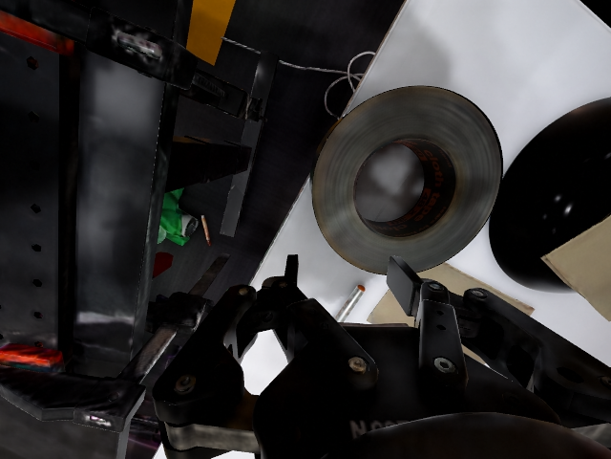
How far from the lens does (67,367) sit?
18.4cm

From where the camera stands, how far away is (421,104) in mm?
167

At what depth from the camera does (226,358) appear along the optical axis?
0.075m

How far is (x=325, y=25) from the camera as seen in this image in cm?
79.0

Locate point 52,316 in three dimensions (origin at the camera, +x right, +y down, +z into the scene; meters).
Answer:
(-0.171, 0.058, 0.161)

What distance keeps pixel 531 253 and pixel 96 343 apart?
1.252 ft

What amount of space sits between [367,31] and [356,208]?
0.901m

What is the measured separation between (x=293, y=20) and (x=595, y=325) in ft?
3.344

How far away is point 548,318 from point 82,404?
0.448m

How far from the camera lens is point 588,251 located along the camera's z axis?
0.622ft

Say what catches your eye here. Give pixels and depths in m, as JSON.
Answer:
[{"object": "silver orange pen", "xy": [358, 294], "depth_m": 0.257}, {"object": "grey tape roll", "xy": [419, 111], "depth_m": 0.169}]

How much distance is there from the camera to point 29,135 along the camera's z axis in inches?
5.00

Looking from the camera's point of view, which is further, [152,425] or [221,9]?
[152,425]

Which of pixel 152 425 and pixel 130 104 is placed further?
pixel 152 425

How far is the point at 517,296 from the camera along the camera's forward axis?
0.274m

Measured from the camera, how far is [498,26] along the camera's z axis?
0.644ft

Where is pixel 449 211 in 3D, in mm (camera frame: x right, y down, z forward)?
(115, -14, 191)

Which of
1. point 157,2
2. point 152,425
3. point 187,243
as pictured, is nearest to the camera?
point 157,2
